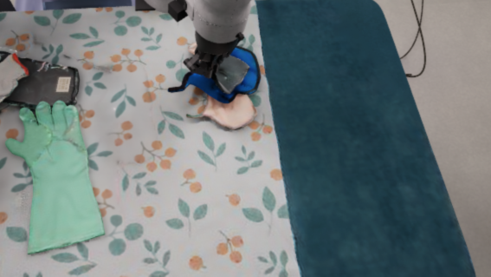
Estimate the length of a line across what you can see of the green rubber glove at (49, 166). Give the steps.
Physical size ≈ 27.5 cm
Edges: (36, 108), (67, 245)
Size in pixels = √((67 − 36)² + (245 − 108)²) = 140 px
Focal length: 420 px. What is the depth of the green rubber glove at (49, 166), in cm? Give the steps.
Distance = focal length × physical size ÷ size in pixels = 420 × 27.5 ÷ 140 = 82.5 cm
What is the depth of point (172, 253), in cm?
75.1
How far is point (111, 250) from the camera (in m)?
0.749
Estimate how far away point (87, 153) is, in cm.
82.6
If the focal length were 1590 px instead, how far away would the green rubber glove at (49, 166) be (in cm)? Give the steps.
Distance = focal length × physical size ÷ size in pixels = 1590 × 27.5 ÷ 140 = 312.3 cm
